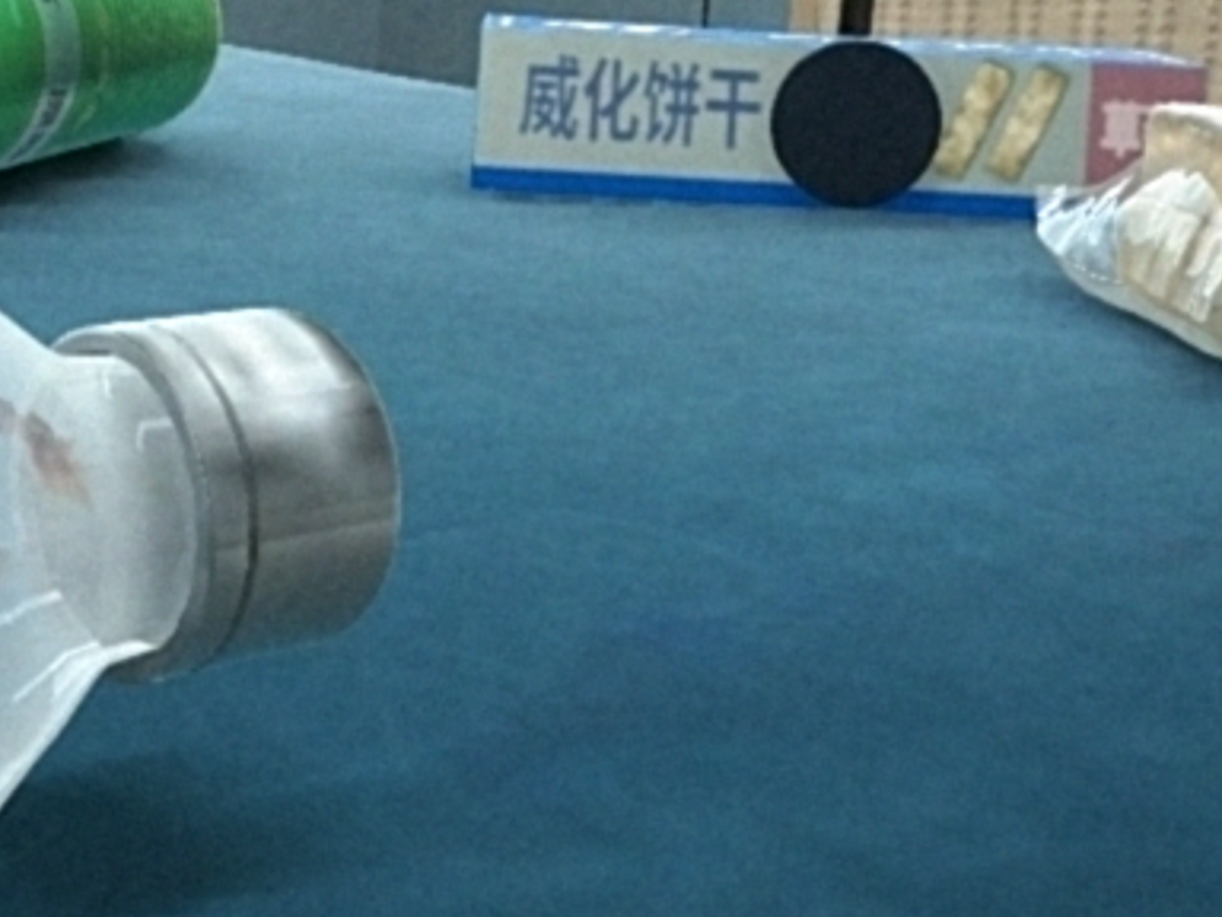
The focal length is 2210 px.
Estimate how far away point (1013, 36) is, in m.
1.527
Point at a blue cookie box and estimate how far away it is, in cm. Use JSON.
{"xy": [1096, 103], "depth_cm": 63.5}
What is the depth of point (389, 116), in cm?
83.5
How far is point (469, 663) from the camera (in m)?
0.255
